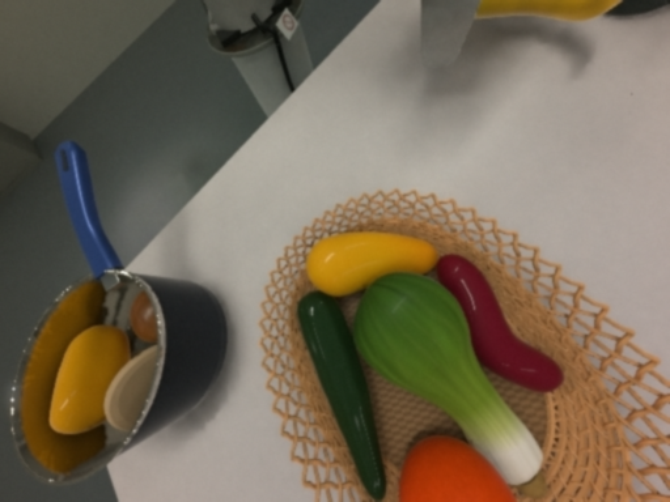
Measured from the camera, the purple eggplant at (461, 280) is 17.0 centimeters away.
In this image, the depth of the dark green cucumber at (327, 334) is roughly 17.5 centimeters.
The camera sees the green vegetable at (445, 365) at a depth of 14.4 centimeters.
